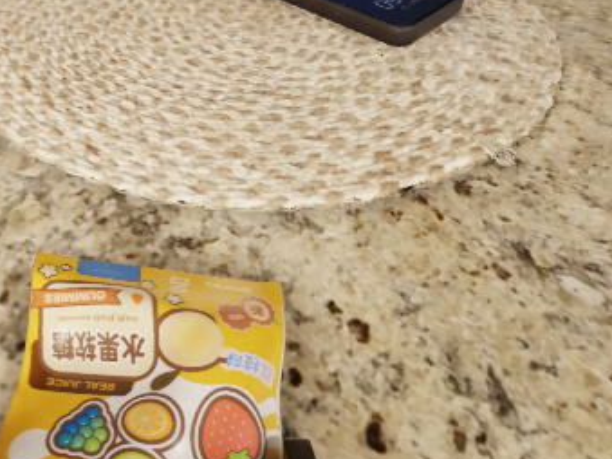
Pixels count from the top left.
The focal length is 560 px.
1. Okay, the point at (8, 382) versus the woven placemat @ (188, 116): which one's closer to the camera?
The point at (8, 382)
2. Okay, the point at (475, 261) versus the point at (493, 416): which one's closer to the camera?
The point at (493, 416)
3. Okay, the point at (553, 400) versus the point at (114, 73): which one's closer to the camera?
The point at (553, 400)
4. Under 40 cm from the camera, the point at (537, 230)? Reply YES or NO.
YES
